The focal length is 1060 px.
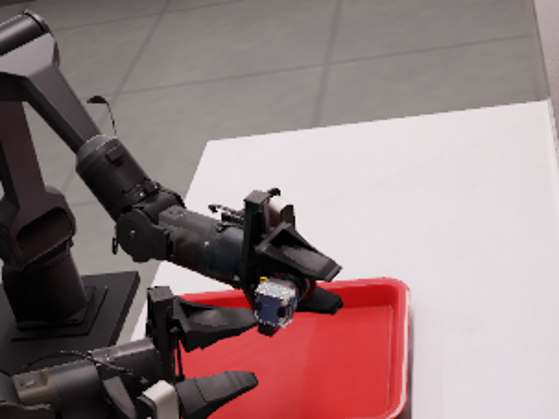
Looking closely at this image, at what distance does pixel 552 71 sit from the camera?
152.3 centimetres

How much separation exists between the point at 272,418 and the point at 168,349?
32.8 cm

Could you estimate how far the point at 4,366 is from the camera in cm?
134.1

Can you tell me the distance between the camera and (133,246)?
1081 millimetres

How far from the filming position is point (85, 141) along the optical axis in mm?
1092

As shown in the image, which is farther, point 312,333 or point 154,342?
point 312,333

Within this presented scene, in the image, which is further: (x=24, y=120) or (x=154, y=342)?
(x=24, y=120)

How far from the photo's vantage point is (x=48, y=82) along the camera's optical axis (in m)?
1.10

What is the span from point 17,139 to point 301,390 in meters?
0.44

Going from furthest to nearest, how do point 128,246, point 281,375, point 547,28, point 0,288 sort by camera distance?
point 547,28 > point 0,288 > point 281,375 > point 128,246

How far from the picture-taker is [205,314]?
0.90 metres

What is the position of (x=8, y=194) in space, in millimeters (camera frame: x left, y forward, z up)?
(332, 1287, 18)

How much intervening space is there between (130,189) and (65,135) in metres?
0.09

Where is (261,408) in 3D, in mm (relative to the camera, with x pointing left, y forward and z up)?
(21, 1178, -220)

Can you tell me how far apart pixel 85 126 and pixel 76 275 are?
33.1 centimetres

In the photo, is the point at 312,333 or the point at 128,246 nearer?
the point at 128,246

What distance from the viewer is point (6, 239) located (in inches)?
50.82

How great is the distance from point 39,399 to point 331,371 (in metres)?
0.45

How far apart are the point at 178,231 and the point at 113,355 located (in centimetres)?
21.1

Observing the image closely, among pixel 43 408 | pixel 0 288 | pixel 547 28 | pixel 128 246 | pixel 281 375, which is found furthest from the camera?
pixel 547 28

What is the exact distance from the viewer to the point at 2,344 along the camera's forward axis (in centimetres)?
138.4

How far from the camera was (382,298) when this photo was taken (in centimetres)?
128.9

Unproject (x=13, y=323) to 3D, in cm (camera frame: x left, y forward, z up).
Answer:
(35.9, 142.0, -15.5)
